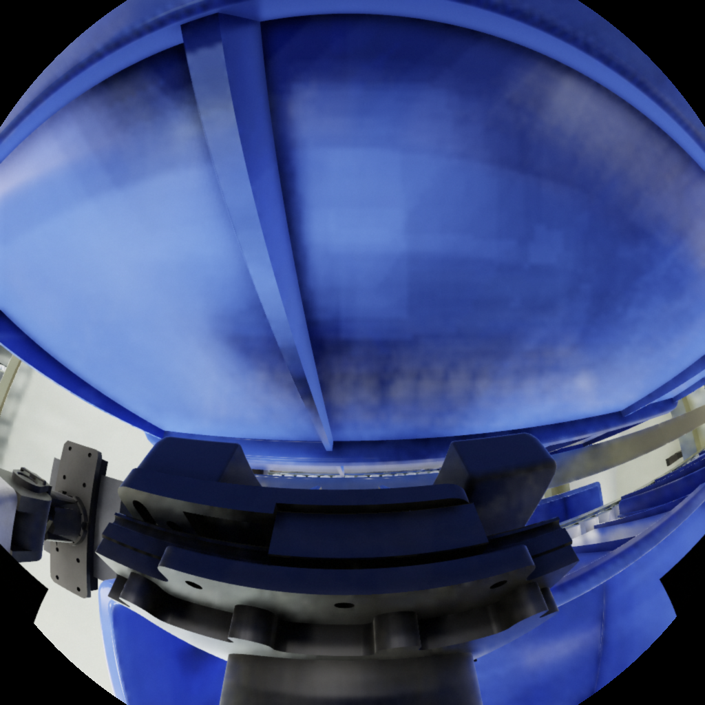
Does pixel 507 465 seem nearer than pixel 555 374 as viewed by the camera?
Yes

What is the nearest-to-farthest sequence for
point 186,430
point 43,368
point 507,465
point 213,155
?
point 213,155, point 507,465, point 43,368, point 186,430

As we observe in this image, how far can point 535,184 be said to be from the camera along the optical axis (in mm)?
30

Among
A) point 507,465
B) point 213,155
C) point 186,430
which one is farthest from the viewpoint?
point 186,430

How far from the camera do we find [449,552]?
30mm

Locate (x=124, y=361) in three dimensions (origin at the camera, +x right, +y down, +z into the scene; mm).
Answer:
(-74, 3, 73)

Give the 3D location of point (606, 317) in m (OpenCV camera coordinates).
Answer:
(0.069, -0.010, 0.056)

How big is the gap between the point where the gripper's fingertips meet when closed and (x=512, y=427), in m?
0.10

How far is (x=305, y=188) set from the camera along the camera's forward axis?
34 millimetres

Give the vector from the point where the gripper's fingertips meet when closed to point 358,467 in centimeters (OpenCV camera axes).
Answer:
(0.7, 2.8, 10.4)

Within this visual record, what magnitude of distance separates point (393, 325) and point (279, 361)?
0.104 feet

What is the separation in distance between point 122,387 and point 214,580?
0.10 meters

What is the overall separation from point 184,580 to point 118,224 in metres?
0.06

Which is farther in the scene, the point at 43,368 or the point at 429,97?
the point at 43,368

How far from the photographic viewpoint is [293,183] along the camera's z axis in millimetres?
33

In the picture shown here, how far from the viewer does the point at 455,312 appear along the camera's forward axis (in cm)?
5.7

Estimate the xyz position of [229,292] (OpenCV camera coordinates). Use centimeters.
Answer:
(-2.3, -1.1, 5.1)

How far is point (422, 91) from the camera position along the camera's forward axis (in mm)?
22

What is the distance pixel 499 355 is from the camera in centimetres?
7.3

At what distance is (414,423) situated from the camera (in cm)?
12.6

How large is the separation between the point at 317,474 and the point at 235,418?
78.0cm

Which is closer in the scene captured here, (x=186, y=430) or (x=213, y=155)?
(x=213, y=155)

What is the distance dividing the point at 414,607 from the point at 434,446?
134mm

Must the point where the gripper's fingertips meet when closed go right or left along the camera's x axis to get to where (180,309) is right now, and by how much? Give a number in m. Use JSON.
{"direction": "left", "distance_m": 0.036}

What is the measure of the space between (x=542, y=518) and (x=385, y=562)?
1029mm

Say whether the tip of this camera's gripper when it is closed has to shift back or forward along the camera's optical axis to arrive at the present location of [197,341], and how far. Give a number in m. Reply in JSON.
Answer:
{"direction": "back", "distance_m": 0.084}

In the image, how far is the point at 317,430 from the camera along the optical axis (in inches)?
4.25
